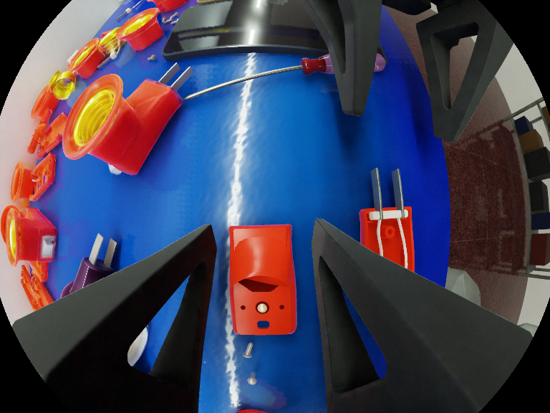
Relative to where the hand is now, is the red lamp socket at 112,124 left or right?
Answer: Looks like left.
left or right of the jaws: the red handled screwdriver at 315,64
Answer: Looks like right.
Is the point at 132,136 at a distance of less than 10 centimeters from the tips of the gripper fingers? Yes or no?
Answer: Yes
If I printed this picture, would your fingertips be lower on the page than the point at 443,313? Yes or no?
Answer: No.
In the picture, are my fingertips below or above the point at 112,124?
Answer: The fingertips appear below the point at 112,124 in the picture.
